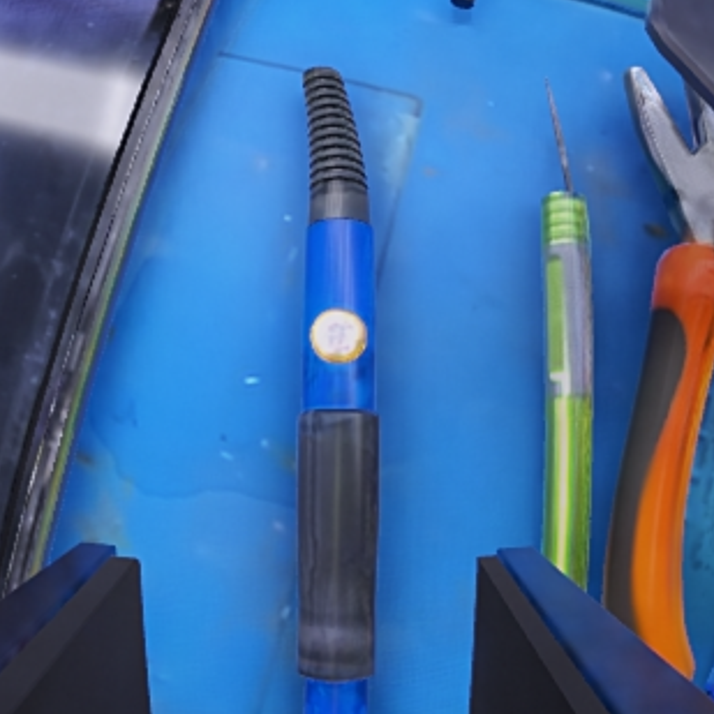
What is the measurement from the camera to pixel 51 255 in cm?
12.6

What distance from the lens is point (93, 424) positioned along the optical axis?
130 millimetres

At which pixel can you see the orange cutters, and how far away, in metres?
(641, 493), 0.116 metres

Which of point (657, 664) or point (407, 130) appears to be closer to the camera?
point (657, 664)

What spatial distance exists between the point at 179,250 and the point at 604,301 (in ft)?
0.27

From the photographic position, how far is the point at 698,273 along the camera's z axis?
0.389 ft

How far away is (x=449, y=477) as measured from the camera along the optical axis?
130 mm

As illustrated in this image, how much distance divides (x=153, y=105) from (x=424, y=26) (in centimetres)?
6.1

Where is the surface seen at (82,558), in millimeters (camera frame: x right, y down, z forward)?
(-27, 21, 68)

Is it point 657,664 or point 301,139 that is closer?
point 657,664

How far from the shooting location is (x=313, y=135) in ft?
0.43

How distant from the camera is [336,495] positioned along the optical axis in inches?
4.52

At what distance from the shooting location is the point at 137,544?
127mm

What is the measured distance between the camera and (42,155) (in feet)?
0.42

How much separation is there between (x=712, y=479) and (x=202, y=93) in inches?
5.12

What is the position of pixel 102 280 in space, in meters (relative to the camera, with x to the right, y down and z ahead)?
(-0.047, -0.013, 0.129)

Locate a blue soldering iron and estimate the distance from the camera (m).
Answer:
(336, 472), 0.115 m
